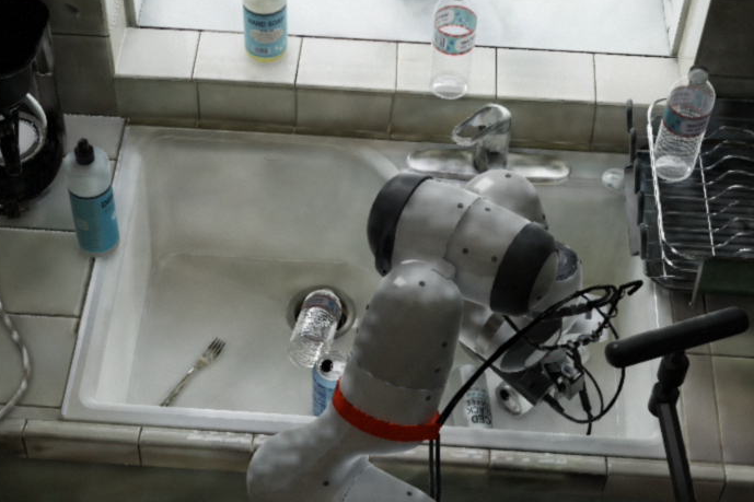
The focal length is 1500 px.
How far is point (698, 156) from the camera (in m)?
2.298
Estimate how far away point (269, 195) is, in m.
2.411
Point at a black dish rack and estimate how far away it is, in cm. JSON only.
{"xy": [735, 280], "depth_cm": 207.1}
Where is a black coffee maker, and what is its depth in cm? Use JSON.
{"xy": [20, 49], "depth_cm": 210.6}
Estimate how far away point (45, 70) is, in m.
2.169
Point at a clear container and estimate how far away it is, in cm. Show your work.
Position in the image: (305, 351)
Opposite edges: (296, 323), (334, 336)
Size in the image = √((334 − 296)² + (336 − 323)²) = 40 px
True size ≈ 6.3 cm
Distance = focal length × true size / size in the image = 1500 × 6.3 / 40 = 236.2 cm
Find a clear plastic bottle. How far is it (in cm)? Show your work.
Position in the image: (447, 43)
Opposite edges: (432, 44), (474, 49)
Size in the image = √((474 − 432)² + (49 − 44)²) = 42 px
True size ≈ 6.3 cm
Distance = focal length × true size / size in the image = 1500 × 6.3 / 42 = 225.0 cm
